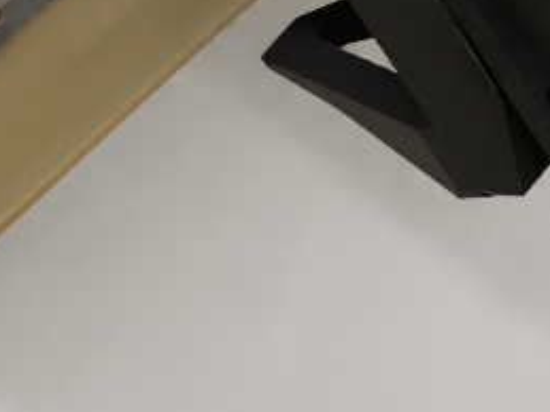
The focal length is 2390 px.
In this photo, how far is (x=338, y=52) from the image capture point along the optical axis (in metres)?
0.490

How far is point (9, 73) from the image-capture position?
54.3cm

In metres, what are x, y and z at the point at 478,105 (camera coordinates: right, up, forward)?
(0.037, 0.018, 0.435)

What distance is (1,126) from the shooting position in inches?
20.62

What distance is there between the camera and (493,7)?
415 millimetres

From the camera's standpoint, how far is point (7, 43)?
0.559 meters

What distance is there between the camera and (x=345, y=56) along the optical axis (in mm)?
487

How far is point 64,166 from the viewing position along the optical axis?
491 mm

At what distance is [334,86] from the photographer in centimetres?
47.8

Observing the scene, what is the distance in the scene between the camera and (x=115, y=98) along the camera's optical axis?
499mm

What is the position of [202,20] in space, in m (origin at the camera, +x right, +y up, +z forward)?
(-0.015, 0.039, 0.504)
